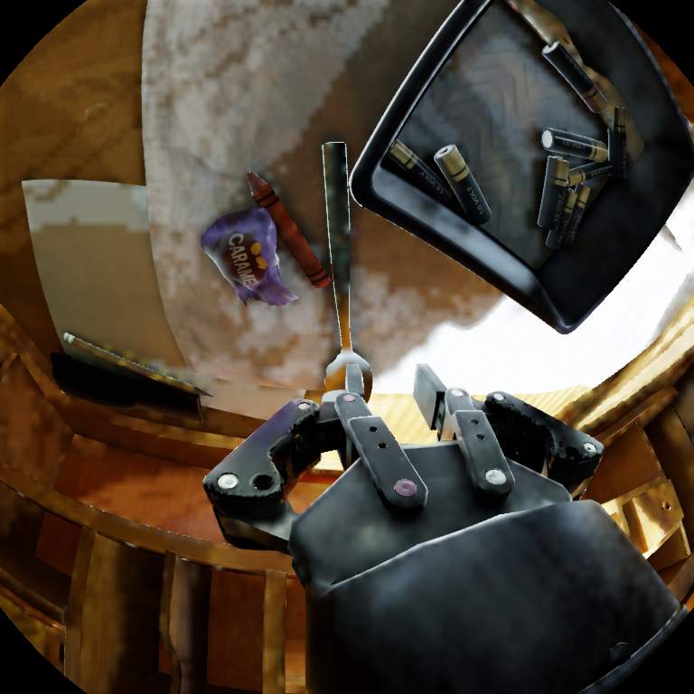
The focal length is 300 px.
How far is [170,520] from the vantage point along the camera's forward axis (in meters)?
0.29

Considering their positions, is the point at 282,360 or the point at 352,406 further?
the point at 282,360

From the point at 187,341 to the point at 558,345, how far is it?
338mm

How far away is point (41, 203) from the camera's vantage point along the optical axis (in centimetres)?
12.2

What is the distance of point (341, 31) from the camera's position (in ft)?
0.29

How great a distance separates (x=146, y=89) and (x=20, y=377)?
0.36 meters

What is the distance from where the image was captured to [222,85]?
10.3cm

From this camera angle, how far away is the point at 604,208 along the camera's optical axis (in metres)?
0.14

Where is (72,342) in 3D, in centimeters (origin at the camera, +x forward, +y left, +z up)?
(20.7, 27.1, 0.5)

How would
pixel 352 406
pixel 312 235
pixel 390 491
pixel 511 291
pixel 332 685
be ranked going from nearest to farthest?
pixel 332 685 → pixel 390 491 → pixel 352 406 → pixel 511 291 → pixel 312 235

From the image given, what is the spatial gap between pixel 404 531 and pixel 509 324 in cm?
21.1

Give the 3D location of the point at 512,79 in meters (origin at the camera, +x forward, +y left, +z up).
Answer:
(0.097, -0.090, 0.145)

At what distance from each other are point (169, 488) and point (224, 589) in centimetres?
15.4

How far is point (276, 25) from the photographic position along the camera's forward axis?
0.08m

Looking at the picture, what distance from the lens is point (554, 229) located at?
0.15m

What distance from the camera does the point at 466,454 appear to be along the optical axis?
0.264 feet

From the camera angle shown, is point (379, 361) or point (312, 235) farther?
point (379, 361)
